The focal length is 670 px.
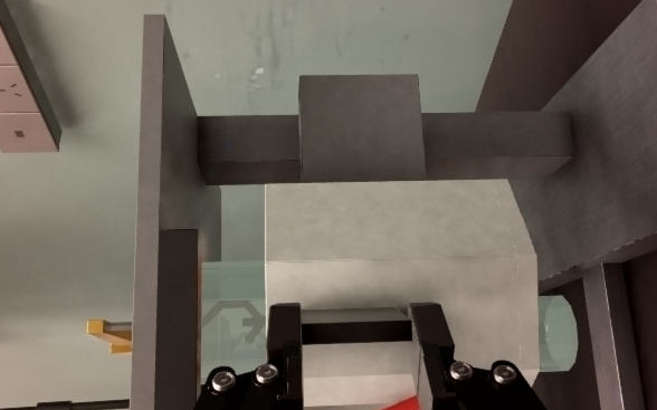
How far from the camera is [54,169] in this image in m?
1.02

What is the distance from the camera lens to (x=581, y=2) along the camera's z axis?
0.39 metres

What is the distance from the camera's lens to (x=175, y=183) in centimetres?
26.5

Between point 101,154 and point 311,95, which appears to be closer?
point 311,95

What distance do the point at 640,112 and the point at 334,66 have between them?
0.62 meters

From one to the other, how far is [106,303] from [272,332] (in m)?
1.34

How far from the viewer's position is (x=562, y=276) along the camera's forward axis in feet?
1.25

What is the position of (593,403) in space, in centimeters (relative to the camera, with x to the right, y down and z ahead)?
(15.0, 11.3, 38.0)

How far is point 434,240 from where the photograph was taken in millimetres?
208

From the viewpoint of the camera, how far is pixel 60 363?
66.12 inches

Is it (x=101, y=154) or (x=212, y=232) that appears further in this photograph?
(x=101, y=154)

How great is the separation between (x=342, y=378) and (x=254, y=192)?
912 millimetres

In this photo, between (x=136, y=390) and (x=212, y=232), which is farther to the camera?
(x=212, y=232)

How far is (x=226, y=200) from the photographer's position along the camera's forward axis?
111.5 centimetres

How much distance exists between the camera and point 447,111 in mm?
959

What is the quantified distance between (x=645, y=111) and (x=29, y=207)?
1.03m

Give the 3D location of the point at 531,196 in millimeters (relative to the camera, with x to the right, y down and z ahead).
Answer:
(123, -5, 408)
